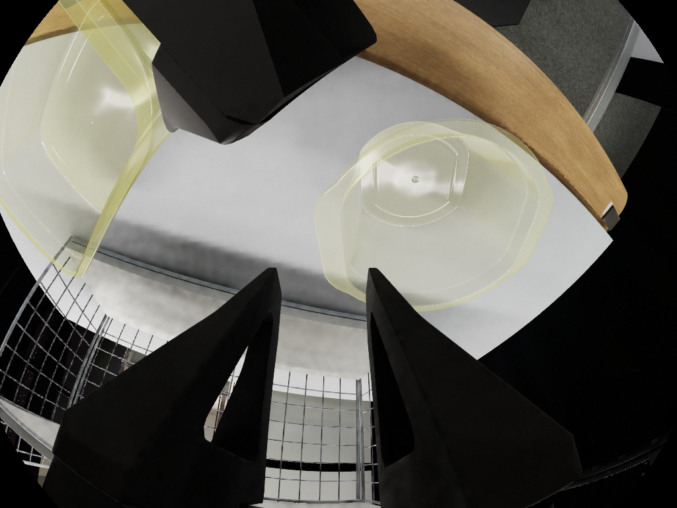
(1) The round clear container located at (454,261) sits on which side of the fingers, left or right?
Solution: right
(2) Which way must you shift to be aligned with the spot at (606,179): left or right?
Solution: right
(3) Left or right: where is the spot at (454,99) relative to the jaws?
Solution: right
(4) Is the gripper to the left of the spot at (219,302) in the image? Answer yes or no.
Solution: no
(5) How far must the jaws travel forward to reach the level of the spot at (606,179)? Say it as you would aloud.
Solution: ten centimetres
